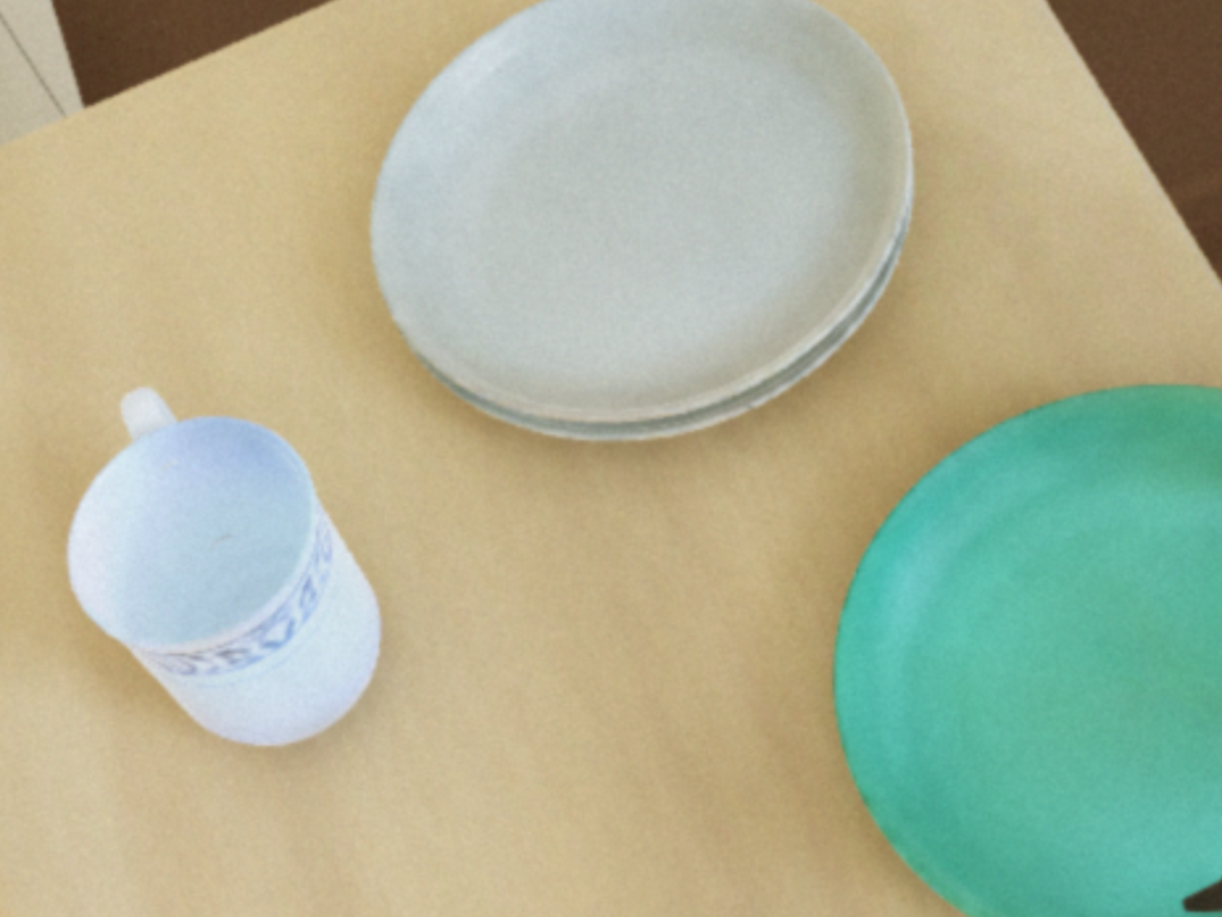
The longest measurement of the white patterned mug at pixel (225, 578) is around 117 mm.
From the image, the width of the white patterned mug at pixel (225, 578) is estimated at 80 mm.
